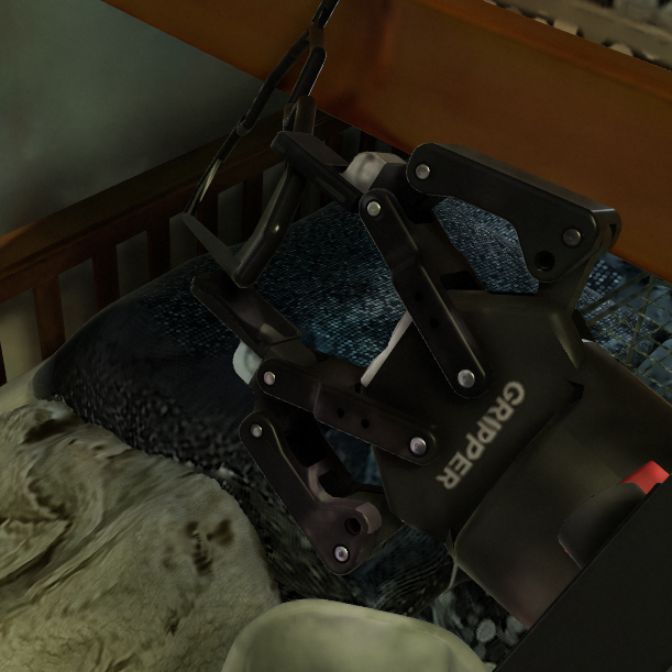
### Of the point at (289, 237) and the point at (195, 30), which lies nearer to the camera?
point at (195, 30)

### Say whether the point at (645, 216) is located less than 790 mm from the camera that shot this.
yes

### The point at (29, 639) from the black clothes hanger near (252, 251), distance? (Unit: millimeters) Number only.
665

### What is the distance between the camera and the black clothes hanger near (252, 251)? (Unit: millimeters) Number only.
300

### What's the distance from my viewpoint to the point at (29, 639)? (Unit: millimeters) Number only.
851

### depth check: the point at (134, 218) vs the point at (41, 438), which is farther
point at (134, 218)

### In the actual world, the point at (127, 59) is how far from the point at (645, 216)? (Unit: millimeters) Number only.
1090

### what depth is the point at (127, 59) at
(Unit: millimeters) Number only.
1383

